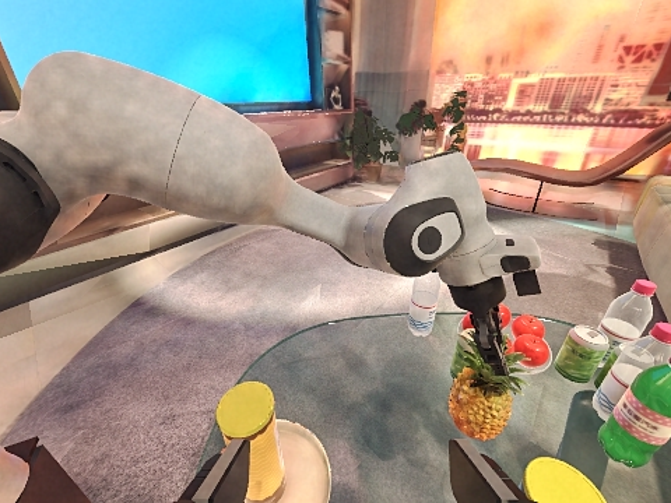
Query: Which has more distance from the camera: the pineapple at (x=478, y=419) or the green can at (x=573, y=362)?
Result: The green can.
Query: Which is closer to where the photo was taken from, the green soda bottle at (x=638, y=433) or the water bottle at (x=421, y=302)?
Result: The green soda bottle.
